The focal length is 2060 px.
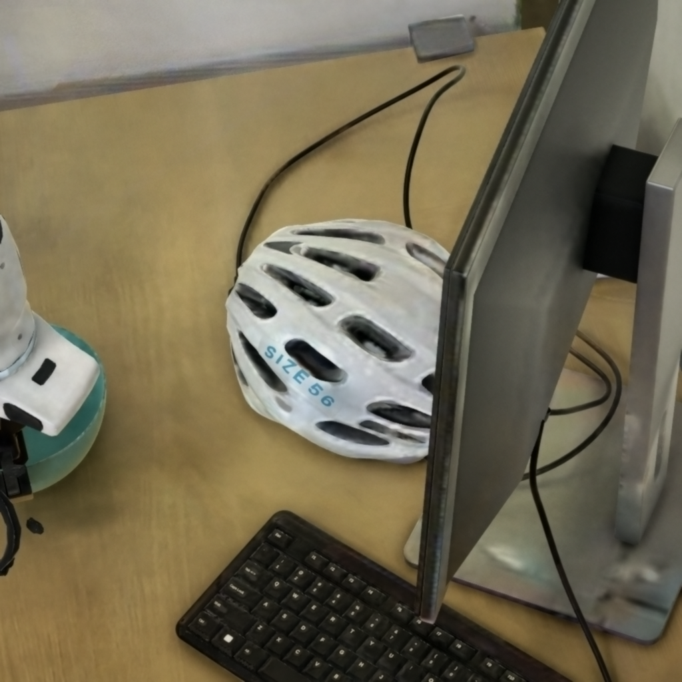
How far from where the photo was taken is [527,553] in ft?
5.420

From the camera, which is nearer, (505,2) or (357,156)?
(357,156)

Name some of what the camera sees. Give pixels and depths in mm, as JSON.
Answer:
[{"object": "black cable", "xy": [239, 262], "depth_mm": 1885}]

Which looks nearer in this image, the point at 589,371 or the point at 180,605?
the point at 180,605

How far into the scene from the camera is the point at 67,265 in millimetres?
1908

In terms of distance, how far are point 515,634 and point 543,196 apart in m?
0.447

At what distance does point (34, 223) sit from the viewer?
194.8cm

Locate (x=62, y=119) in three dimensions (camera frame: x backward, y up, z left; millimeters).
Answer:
(-2048, 220, 276)

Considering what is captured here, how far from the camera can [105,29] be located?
2059mm

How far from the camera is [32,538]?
5.560ft

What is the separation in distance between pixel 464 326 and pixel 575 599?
0.446 m

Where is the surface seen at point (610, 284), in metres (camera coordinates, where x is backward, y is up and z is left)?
(-1.862, 0.051, -0.243)

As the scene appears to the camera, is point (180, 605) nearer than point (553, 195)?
No

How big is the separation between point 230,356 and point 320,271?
0.508 ft

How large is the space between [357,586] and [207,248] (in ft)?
1.421

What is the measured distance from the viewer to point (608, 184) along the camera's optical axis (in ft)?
4.636

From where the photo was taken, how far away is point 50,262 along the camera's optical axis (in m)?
1.912

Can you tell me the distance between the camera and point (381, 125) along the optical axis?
2.021 m
